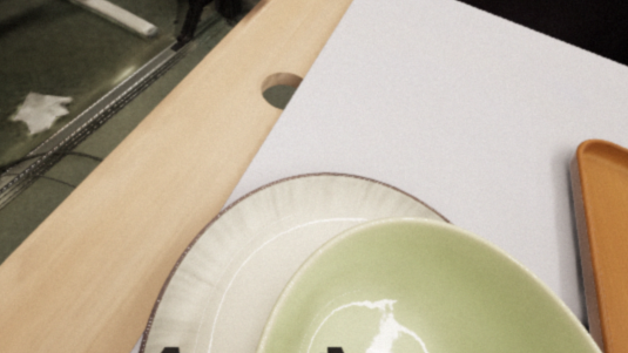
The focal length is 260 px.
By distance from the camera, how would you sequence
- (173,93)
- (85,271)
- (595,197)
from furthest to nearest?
(595,197) → (173,93) → (85,271)

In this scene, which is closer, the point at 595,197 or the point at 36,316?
the point at 36,316

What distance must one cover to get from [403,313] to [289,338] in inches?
2.47

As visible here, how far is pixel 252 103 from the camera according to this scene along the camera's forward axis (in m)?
0.23

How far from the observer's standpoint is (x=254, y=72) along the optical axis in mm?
253

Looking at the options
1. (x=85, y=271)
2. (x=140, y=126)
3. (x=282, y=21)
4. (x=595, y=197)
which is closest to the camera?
(x=85, y=271)

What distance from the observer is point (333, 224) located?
16.9 centimetres

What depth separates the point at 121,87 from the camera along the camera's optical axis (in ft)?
2.83

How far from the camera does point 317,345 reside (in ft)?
0.42

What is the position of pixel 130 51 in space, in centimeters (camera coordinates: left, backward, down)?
(78.8, -101.0, -53.0)

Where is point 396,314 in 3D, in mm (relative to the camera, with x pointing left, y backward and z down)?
(-40, -144, 72)

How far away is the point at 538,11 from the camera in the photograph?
120.6 centimetres

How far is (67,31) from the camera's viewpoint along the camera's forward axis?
979mm

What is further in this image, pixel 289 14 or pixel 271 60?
pixel 289 14

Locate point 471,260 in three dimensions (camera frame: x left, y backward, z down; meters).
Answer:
(-0.063, -0.120, 0.035)

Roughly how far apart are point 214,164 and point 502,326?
19.0 cm

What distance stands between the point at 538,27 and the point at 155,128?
161.5 centimetres

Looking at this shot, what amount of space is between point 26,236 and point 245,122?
87.5 cm

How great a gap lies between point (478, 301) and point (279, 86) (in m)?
1.11

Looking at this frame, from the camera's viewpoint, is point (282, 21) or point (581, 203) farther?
point (282, 21)

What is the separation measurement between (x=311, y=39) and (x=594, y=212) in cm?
29.4

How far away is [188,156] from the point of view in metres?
0.20

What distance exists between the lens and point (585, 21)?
1212 millimetres
